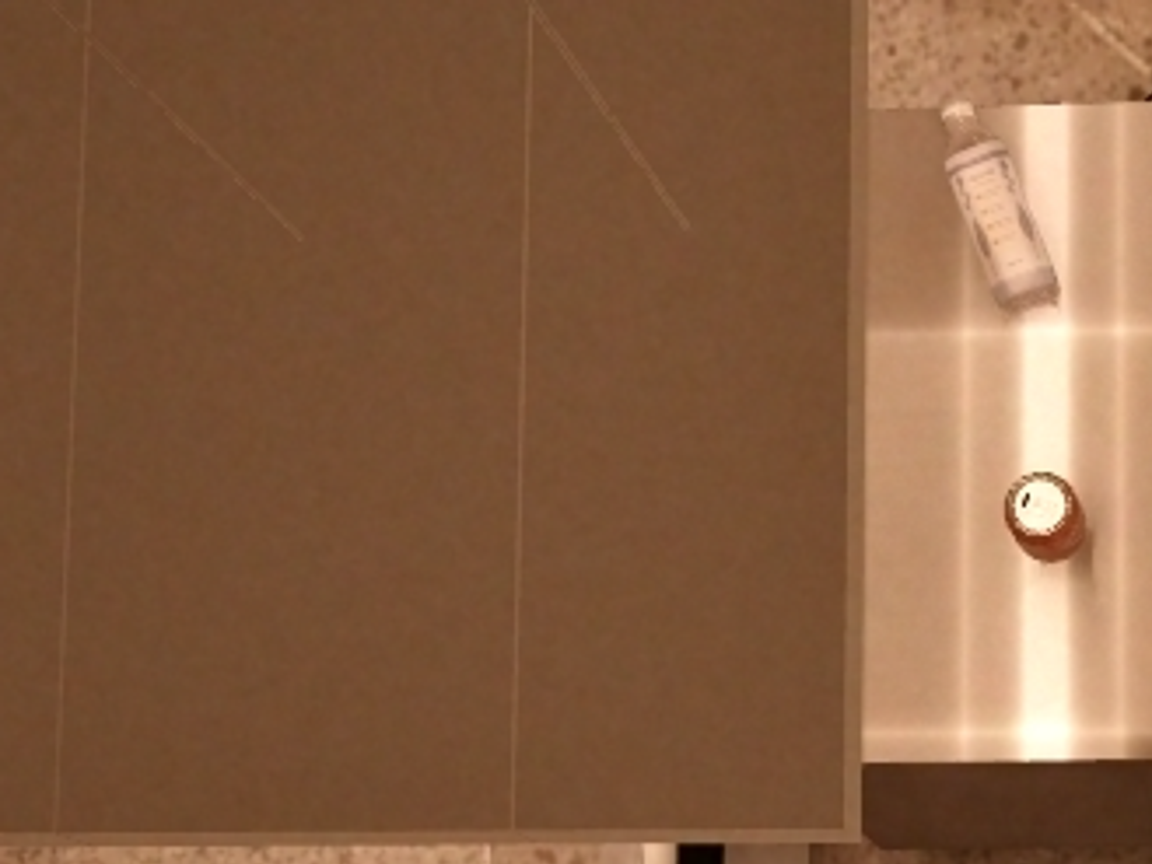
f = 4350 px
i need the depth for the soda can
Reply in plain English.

Somewhere near 3.81 meters.

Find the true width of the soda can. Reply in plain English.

It's about 0.06 meters across.

